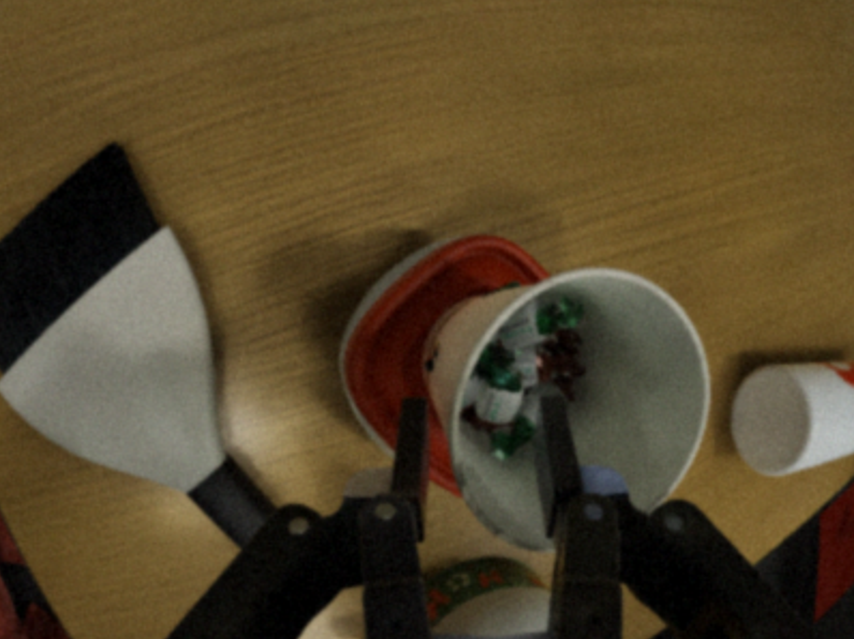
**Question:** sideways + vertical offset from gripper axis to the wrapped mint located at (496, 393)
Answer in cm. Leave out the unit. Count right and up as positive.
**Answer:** (0.7, -2.5)

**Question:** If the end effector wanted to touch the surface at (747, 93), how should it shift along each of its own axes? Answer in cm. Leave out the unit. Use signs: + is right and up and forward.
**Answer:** (26.0, 7.4, 34.3)

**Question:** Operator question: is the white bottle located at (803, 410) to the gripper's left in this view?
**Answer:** no

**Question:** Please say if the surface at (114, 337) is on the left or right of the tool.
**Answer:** left

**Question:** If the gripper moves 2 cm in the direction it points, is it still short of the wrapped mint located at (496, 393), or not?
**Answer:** yes

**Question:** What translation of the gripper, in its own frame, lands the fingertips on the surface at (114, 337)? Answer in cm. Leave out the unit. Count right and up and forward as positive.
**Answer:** (-19.3, -2.6, 8.2)

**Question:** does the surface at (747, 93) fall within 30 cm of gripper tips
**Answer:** no

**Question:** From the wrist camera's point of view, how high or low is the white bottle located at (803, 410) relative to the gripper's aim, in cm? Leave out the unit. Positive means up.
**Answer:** -12.6

